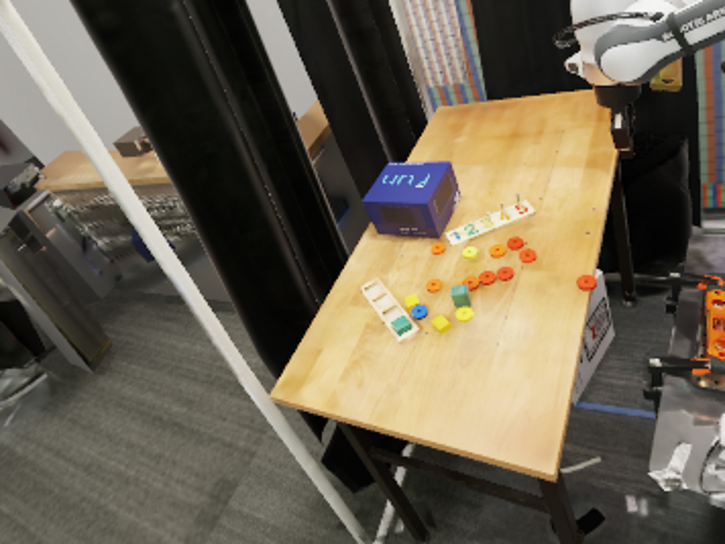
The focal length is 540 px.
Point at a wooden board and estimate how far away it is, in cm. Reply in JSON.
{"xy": [379, 300], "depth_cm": 129.6}
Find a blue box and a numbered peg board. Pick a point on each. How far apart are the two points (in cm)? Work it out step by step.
Blue box: at (420, 196), depth ≈ 135.4 cm
Numbered peg board: at (459, 239), depth ≈ 134.1 cm
Gap in the image plane ≈ 14.1 cm
Depth gap = 135.4 − 134.1 = 1.3 cm
Distance = √(gap in the image plane² + depth gap²) = √(14.1² + 1.3²) = 14.2 cm
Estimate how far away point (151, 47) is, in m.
1.053
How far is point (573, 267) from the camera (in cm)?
115.1
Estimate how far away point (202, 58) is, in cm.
110.2
